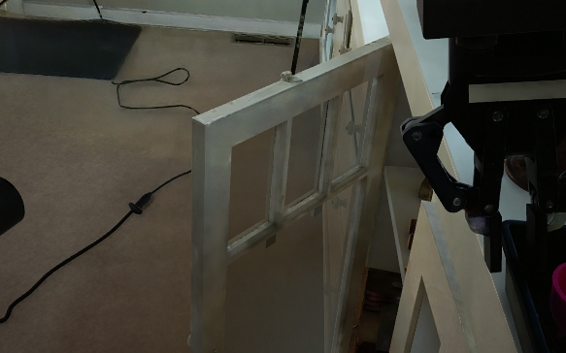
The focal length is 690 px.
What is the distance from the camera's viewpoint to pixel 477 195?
16.44 inches

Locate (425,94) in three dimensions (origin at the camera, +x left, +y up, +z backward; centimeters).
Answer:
(-16.1, 9.2, -77.7)

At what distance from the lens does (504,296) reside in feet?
1.591

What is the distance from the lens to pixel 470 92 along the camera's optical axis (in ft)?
1.291

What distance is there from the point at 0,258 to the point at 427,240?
5.646ft

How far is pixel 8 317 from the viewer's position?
6.250 ft

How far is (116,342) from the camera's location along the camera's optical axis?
1.859m

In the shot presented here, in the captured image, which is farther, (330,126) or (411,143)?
(330,126)

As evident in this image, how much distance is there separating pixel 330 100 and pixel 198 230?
314mm

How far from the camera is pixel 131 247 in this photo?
7.219 feet

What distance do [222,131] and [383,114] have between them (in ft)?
1.443

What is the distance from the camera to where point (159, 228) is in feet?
7.527

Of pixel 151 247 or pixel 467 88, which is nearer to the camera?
pixel 467 88

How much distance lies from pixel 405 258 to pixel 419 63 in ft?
1.331

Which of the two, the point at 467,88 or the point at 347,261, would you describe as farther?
the point at 347,261

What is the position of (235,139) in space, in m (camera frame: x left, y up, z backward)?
(0.065, 0.051, -0.951)

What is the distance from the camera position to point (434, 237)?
720mm

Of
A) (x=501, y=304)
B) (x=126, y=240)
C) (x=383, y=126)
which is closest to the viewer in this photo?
(x=501, y=304)

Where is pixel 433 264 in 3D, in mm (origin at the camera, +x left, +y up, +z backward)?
(-156, -91, -714)

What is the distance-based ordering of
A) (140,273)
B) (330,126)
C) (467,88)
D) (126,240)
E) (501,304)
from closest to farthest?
(467,88)
(501,304)
(330,126)
(140,273)
(126,240)

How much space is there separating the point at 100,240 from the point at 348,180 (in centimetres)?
118.6

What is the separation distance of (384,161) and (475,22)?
107.3 cm

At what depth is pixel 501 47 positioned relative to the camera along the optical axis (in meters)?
0.361
